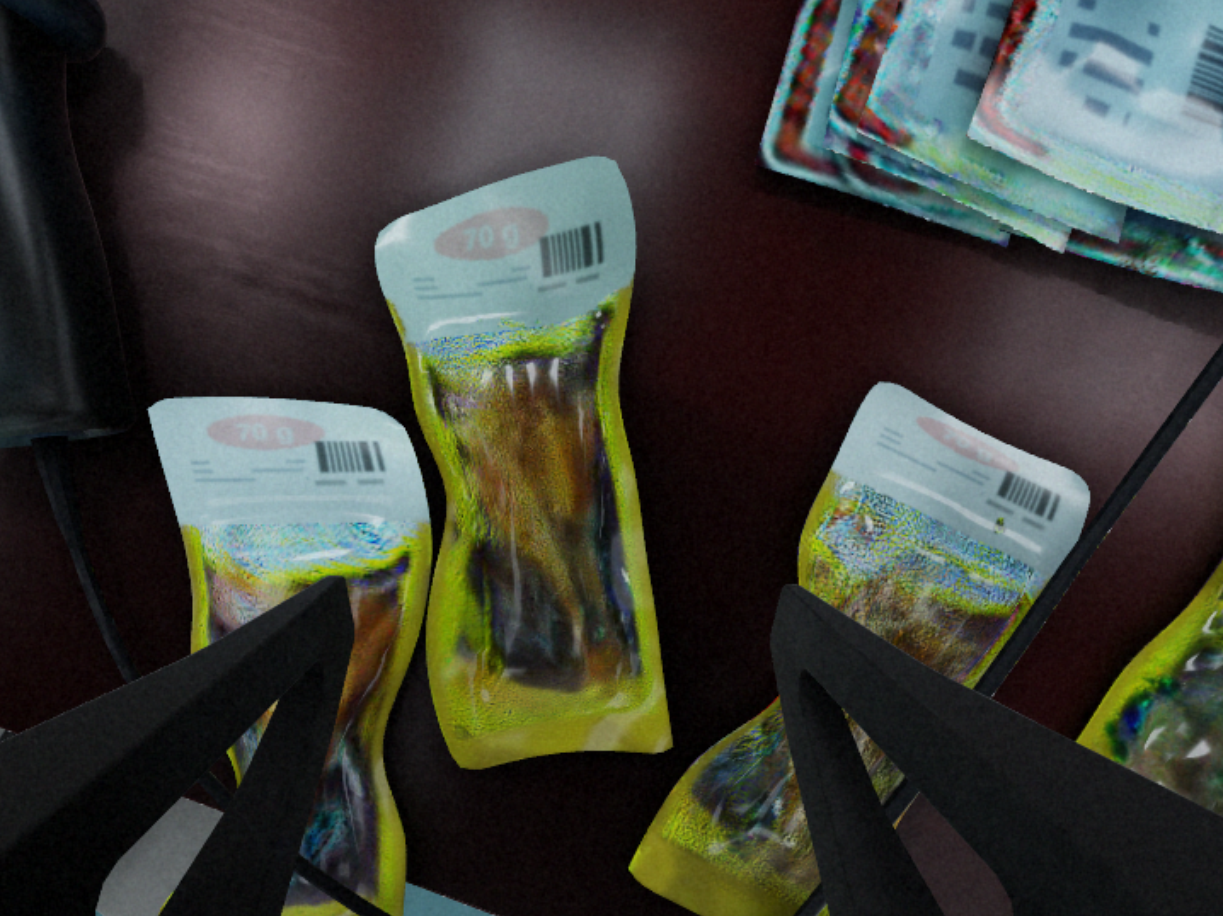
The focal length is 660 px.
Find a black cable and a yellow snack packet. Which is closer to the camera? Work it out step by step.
Black cable: at (1152, 460), depth: about 16.3 cm
Yellow snack packet: at (539, 472), depth: about 19.1 cm
Depths: 16.3 < 19.1
Closer: black cable
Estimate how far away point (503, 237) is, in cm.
20.3
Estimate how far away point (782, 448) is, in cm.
21.1
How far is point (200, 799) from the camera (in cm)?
21.1
